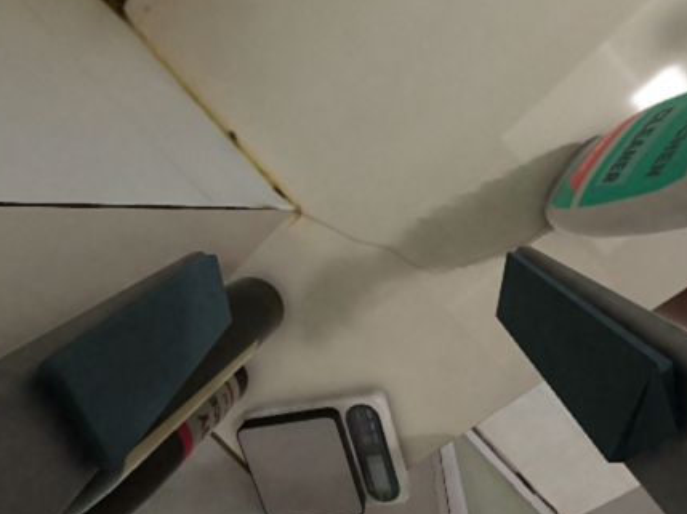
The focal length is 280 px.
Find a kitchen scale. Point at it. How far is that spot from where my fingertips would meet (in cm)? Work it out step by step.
Where the fingertips would meet: pixel (361, 287), depth: about 8.0 cm
Kitchen scale: pixel (357, 436), depth: about 30.2 cm
Ahead = object depth - fingertip depth = 30.2 - 8.0 = 22.2 cm
Right of the fingertips: about -0.7 cm
Down from the fingertips: about 17.6 cm
Straight-line distance = sqrt(ahead^2 + right^2 + down^2) = sqrt(22.2^2 + (-0.7)^2 + 17.6^2) = 28.3 cm
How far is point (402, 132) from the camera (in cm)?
25.7
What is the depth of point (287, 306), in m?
0.305
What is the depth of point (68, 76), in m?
0.147
